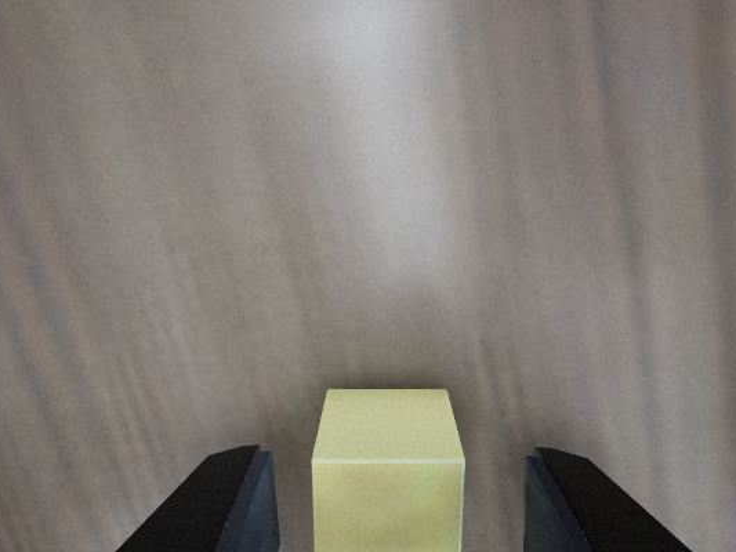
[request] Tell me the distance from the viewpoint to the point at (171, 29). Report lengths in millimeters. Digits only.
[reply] 114
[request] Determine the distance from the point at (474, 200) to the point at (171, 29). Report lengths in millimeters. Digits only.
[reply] 73
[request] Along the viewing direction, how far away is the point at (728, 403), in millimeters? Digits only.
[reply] 131
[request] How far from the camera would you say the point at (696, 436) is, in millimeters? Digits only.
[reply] 133
